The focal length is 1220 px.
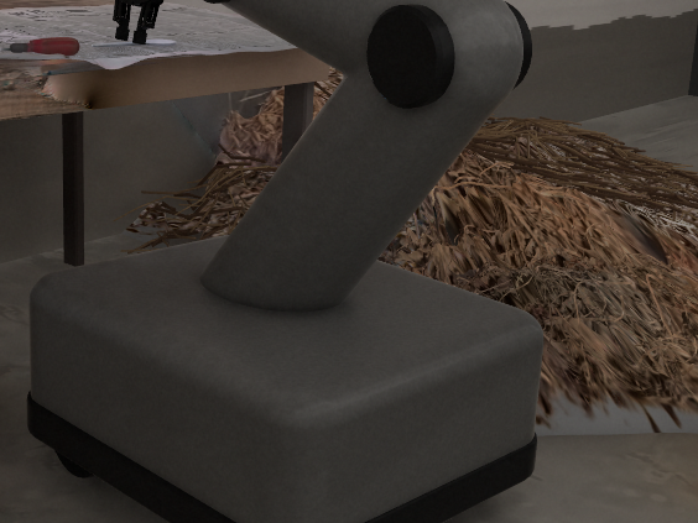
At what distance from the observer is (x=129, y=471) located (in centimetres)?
152.0

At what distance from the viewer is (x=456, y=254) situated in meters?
2.54

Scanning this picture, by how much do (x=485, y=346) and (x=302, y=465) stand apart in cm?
31.2

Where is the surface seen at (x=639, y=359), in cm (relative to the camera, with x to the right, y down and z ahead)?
(48.9, 16.5, 204.6)

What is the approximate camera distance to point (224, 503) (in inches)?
55.06

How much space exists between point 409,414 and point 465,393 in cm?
10.5

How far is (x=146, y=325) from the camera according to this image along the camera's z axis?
1492 mm

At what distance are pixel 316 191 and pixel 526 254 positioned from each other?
1.18m

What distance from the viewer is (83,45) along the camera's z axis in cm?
178.0

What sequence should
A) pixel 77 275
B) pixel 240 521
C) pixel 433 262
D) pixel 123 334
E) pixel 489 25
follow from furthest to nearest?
pixel 433 262 → pixel 77 275 → pixel 123 334 → pixel 240 521 → pixel 489 25

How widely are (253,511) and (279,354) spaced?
18.2cm

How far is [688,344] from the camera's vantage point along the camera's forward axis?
2.08m

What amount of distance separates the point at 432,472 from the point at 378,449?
12.0 centimetres

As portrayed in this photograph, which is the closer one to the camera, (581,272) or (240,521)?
(240,521)

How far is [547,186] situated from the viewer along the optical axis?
254.6cm

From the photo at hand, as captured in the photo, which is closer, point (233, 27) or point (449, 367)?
point (449, 367)

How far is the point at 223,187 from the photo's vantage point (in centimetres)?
271.3

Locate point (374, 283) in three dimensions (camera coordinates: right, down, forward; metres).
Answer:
(0.035, 0.031, 1.688)

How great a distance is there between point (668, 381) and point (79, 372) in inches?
38.37

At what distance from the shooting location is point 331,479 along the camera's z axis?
1.34m

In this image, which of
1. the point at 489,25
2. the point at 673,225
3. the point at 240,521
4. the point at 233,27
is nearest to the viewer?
the point at 489,25

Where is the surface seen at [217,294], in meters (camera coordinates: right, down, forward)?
(-0.173, 0.044, 1.605)
